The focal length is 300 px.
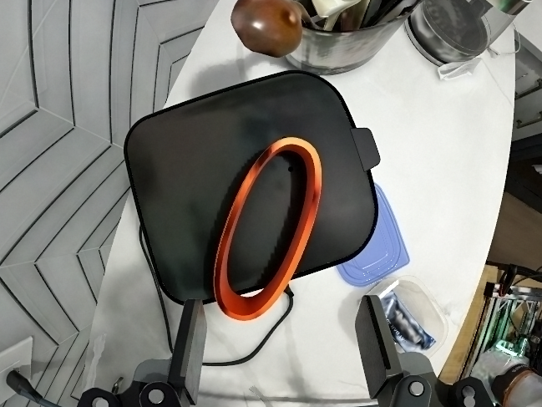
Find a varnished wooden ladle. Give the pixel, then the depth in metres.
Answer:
[269,21], 0.221 metres

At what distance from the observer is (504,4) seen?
10.62 inches

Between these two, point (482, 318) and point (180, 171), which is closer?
point (180, 171)

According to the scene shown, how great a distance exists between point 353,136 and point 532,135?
4.180 feet

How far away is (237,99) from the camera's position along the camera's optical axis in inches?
7.67

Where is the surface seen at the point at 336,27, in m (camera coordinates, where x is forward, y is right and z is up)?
(0.458, 0.117, 0.308)

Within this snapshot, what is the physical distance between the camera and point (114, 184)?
383 millimetres

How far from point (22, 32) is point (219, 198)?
19.4 cm

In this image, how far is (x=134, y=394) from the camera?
7.5cm

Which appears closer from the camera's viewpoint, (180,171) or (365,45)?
(180,171)

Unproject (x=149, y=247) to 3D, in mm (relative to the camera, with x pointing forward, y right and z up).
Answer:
(195, -83, -31)

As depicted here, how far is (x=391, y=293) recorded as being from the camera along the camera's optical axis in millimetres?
420

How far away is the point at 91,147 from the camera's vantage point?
0.29 m

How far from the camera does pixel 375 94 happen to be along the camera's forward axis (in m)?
0.46

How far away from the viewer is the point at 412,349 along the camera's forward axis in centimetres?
39.3

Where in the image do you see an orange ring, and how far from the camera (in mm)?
(268, 297), 168 mm

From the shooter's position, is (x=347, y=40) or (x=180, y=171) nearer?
(x=180, y=171)

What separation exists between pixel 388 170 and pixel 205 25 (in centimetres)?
39.9

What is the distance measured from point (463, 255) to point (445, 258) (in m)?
0.04
